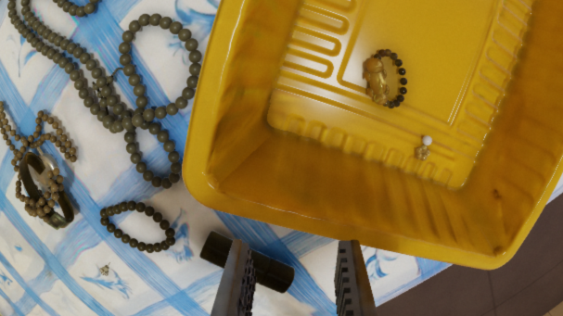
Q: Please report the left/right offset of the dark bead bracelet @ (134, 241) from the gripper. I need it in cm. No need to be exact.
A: Just about 14 centimeters left.
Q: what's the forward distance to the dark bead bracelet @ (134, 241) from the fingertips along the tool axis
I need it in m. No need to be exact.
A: Roughly 0.08 meters.
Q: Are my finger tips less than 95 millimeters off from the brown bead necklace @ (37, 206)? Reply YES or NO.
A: NO
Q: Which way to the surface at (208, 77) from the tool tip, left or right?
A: Looks like left.
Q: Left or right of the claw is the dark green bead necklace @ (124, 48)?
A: Should be left.
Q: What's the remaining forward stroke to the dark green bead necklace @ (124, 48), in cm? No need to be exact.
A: That'd be 10 centimeters.
